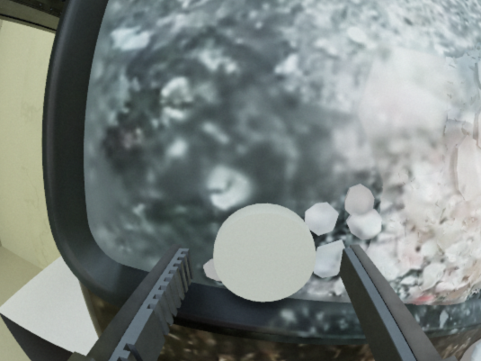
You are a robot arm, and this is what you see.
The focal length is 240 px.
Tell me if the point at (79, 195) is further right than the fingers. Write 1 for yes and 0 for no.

0

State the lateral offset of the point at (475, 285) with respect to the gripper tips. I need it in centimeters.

12.9 right

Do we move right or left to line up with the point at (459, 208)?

right

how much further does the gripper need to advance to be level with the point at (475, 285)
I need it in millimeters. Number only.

9

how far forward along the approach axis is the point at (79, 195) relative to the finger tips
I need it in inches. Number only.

0.4

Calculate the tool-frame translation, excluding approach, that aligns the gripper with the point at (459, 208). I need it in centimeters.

9.0 right, then 1.7 up

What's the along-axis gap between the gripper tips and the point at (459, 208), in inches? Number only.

0.3

